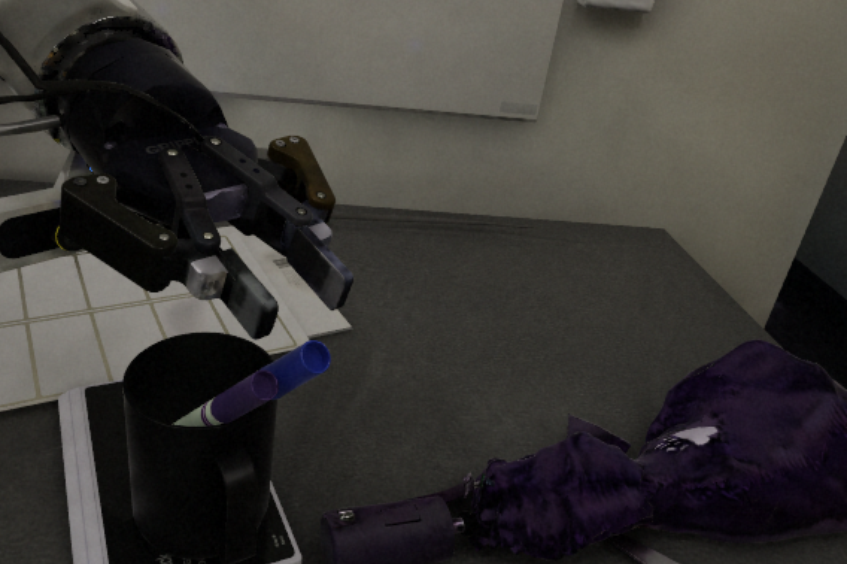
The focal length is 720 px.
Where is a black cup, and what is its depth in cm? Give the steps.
Position in the image: (191, 499)
Edge pixels: (199, 333), (199, 559)
Apparent span = 559 - 333 = 226 px
Physical span ≈ 12.4 cm
Distance = focal length * physical span / apparent span = 720 * 12.4 / 226 = 39.5 cm
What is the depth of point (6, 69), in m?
0.35
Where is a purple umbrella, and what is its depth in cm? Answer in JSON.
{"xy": [729, 434], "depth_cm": 48.4}
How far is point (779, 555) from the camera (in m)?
0.48
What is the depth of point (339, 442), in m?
0.53
